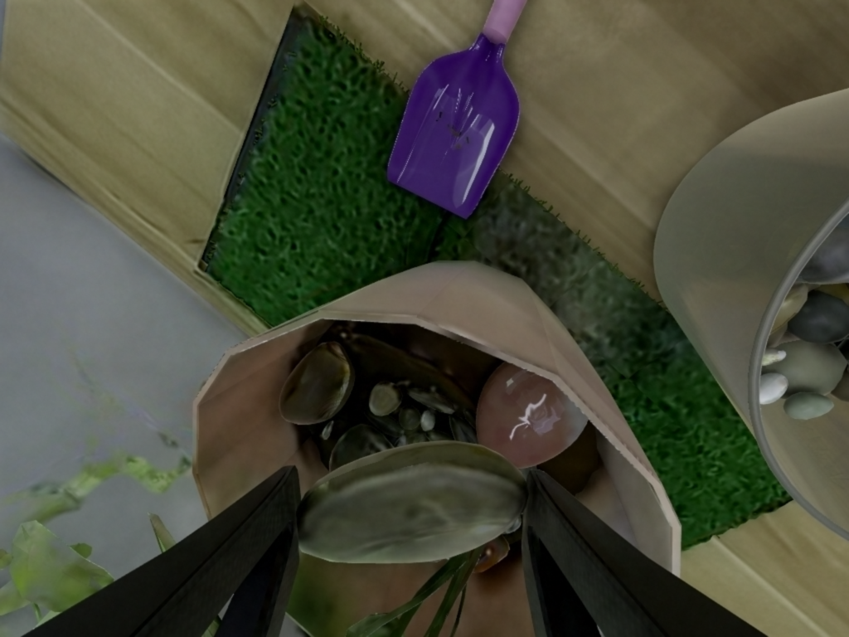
The approach depth from the fingertips to the purple shovel at <424, 140> is about 0.211 m.
The sideways and vertical offset from the gripper's axis to the purple shovel at <424, 140> is 0.007 m to the right and 0.097 m up.
Measured left/right from the fingertips, the olive tan stone at <388, 397> sits 0.015 m to the left.
To be level with the dark brown pebble at <333, 371>, the gripper must still advance 0.106 m.
The lateral offset of the dark brown pebble at <333, 371> from the gripper fingertips is 0.044 m to the left.
To grasp the grey green pebble at <814, 408>, the jaws have to slide right.
The range from the camera to the olive tan stone at <388, 397> is 0.208 m.
